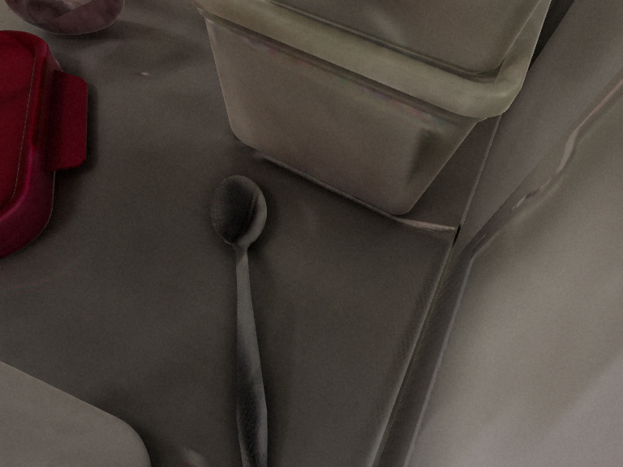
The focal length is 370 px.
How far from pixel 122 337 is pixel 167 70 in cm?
25.1

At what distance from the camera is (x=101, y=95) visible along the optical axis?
0.313m

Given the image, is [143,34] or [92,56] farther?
[143,34]

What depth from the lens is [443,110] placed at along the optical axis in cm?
18.3

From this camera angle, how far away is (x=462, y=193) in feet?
0.975

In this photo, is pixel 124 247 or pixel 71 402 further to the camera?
pixel 124 247

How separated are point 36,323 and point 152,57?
262 mm

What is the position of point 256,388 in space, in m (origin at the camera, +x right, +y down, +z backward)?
(-0.027, 0.078, -0.187)

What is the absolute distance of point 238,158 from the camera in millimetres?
290

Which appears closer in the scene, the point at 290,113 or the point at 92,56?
the point at 290,113

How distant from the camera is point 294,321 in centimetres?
22.0

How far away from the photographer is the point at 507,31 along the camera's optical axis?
0.160m

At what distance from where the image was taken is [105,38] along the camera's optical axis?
359mm

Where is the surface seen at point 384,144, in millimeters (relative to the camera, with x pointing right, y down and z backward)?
(44, -53, -221)

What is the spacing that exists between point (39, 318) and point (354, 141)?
0.205 meters

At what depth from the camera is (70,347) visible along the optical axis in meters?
0.197

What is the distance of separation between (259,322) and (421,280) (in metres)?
0.109
